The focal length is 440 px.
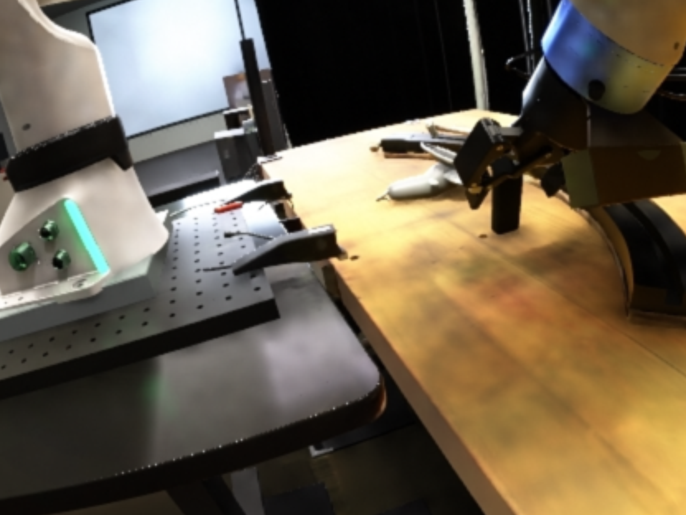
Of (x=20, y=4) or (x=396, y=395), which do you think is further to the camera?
(x=396, y=395)

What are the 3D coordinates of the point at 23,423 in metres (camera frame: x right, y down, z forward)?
(-0.248, 0.130, 0.263)

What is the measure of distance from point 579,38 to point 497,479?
9.88 inches

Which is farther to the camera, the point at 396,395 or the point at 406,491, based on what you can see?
the point at 396,395

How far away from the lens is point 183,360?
316 millimetres

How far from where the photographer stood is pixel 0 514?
0.199 meters

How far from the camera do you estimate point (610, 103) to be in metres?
0.230

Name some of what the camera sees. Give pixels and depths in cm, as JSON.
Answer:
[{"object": "black curved track", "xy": [673, 291], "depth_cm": 25.6}]

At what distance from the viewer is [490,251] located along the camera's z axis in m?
0.401

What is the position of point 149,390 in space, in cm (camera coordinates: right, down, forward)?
(-14.0, 9.6, 28.8)

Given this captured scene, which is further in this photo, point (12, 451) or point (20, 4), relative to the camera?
point (20, 4)

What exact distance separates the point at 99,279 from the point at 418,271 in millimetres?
289

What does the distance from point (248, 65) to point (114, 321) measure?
66.6cm

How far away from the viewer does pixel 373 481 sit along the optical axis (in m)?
0.987

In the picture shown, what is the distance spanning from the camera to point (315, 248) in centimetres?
38.7

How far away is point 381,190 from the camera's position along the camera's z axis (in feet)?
2.018

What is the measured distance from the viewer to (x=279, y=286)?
39.7 centimetres

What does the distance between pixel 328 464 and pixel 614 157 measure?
1046 mm
